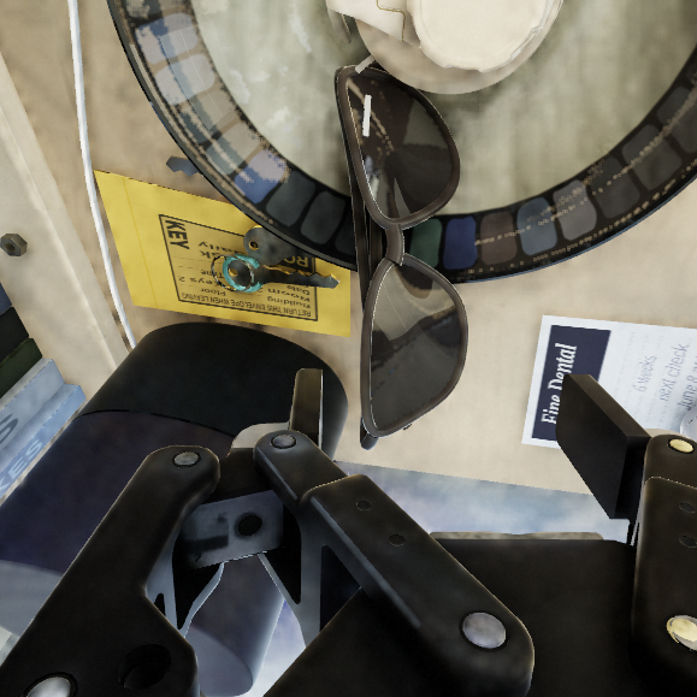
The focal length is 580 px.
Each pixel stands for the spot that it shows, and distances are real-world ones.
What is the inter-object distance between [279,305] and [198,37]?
0.488ft

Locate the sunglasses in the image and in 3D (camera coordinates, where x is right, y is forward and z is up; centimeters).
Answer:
(423, 159), at (2.7, 20.5, 6.9)

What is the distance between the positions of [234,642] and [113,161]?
22.8cm

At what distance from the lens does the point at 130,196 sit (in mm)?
299

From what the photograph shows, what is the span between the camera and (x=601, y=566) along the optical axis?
91 millimetres

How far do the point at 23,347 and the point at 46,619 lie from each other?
335mm

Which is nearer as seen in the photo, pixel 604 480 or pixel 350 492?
pixel 350 492

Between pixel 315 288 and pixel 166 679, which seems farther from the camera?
pixel 315 288

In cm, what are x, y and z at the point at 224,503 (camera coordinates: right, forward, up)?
(-2.3, 11.2, -2.9)

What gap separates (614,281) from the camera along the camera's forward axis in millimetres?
263

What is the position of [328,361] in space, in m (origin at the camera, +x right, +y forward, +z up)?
(-0.012, 0.343, -0.007)

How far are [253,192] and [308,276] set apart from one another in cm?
8.4

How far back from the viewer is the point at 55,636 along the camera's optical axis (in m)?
0.075

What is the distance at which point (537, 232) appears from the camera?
206mm

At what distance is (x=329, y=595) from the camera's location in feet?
0.326

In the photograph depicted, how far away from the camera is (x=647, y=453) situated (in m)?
0.120

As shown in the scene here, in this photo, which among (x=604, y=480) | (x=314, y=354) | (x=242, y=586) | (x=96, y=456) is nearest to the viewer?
(x=604, y=480)

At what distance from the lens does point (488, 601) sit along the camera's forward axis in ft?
0.247
